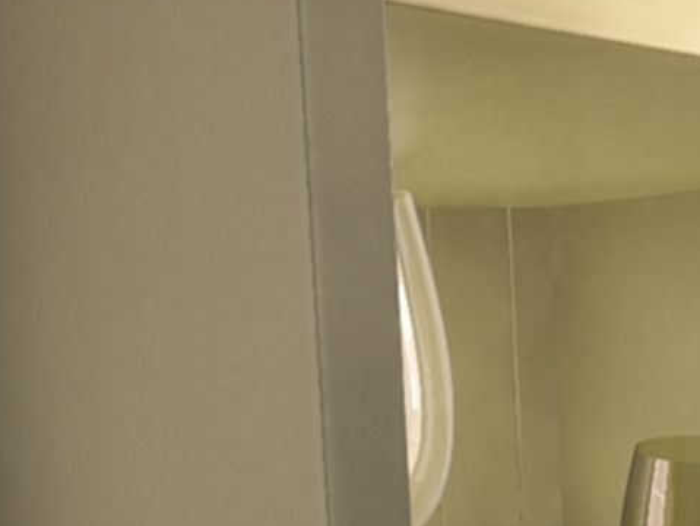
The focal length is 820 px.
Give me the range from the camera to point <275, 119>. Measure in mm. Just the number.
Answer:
95
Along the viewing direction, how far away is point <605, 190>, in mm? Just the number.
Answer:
412
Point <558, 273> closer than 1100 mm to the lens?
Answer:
Yes
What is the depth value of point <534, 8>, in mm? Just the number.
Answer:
114
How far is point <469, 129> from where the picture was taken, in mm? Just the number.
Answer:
198
